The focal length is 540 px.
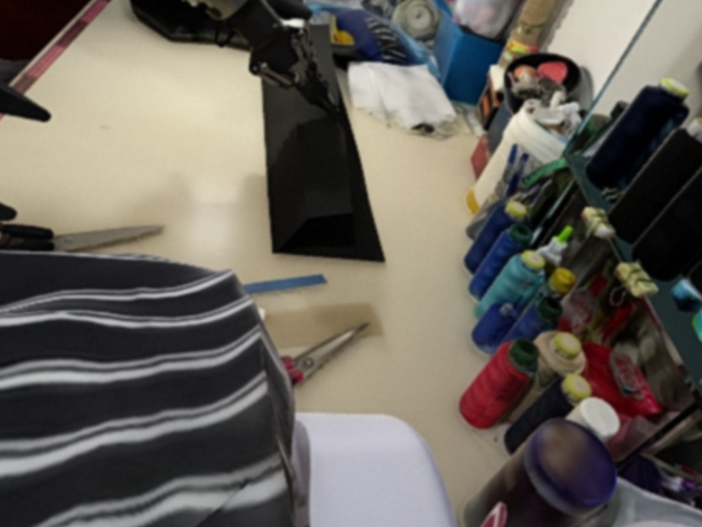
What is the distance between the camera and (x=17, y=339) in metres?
0.145

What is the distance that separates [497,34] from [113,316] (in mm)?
1016

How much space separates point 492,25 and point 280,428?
102.7cm

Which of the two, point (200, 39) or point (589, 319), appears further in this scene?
point (200, 39)

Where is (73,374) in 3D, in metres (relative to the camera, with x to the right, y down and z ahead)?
(-0.068, 0.027, 0.141)

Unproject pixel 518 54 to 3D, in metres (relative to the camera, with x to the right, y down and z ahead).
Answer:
(0.308, -0.383, 0.962)

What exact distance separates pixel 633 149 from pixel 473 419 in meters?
0.311

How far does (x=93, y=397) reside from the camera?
13.6 centimetres

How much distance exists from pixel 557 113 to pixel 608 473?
48.0 centimetres

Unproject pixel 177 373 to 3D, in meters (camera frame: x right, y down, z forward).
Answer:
(-0.045, 0.028, 0.147)

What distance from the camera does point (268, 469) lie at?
11.6 centimetres

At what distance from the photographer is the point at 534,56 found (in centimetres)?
83.9

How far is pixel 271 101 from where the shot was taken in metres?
0.856

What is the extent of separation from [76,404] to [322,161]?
1.845 ft

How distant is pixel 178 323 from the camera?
168mm

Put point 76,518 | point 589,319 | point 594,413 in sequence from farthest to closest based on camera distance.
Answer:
point 589,319 > point 594,413 > point 76,518

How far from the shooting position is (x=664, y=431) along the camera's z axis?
0.400 meters

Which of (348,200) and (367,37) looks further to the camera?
(367,37)

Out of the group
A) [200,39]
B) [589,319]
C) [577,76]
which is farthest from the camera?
[200,39]

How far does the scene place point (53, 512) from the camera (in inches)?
4.44

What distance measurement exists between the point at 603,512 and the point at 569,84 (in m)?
0.639

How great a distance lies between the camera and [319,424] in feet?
0.662
